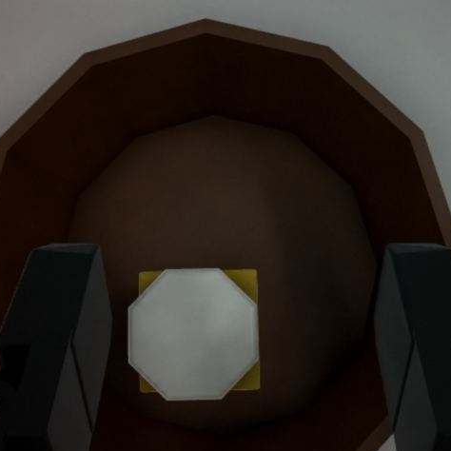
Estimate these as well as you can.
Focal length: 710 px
How far do I shift left or right to line up with the spot at 279,97?

0.8 cm to the right

Is the spot at 112,51 on the gripper's right or left side?

left

In gripper-forward terms, how far away is the spot at 279,97 from the tips?

approximately 7.0 cm

How far does the arm still need to advance before the fingertips are even with the spot at 112,51?

approximately 5.8 cm

